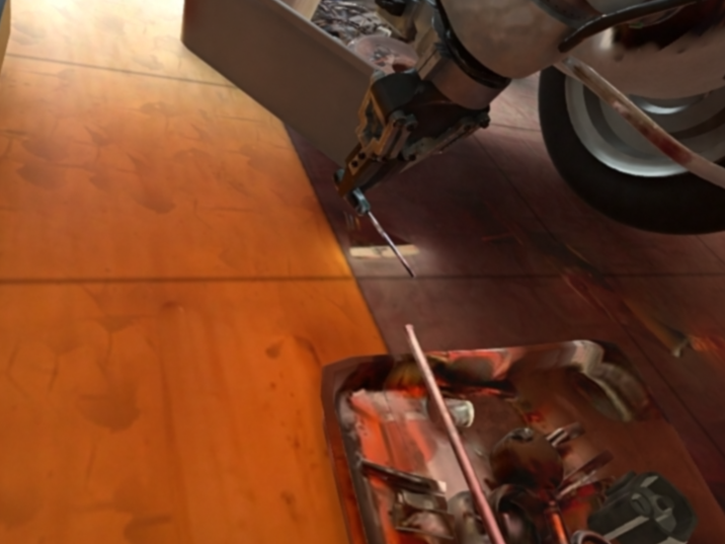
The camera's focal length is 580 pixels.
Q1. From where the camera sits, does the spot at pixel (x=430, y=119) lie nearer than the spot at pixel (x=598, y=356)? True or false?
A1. true

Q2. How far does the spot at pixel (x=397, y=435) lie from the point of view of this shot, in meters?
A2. 0.397

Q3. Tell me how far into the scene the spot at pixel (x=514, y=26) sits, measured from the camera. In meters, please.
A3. 0.302

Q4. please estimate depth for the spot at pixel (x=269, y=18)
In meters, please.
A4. 0.565

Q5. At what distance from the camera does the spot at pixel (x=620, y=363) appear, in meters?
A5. 0.502

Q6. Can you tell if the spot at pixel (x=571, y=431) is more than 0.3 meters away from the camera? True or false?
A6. true

